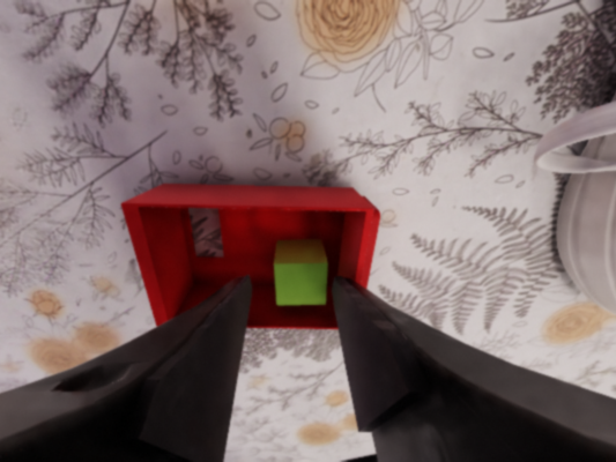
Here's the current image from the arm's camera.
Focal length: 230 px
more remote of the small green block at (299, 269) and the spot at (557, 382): The small green block at (299, 269)
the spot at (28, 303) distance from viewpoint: 14 cm
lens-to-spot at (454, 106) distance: 11 cm
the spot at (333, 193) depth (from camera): 11 cm
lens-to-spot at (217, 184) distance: 12 cm
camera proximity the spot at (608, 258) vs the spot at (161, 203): The spot at (161, 203)
